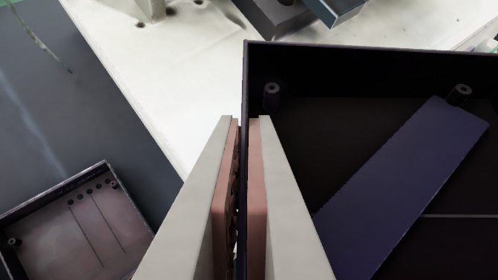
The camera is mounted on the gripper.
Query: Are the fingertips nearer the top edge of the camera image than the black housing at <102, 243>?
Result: Yes.
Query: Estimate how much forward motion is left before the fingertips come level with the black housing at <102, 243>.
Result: 13cm.
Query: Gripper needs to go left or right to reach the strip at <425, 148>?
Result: Right.
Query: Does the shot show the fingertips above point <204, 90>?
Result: No.
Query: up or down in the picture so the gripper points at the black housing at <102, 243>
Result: Down.
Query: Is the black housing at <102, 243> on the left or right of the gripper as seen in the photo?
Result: Left.
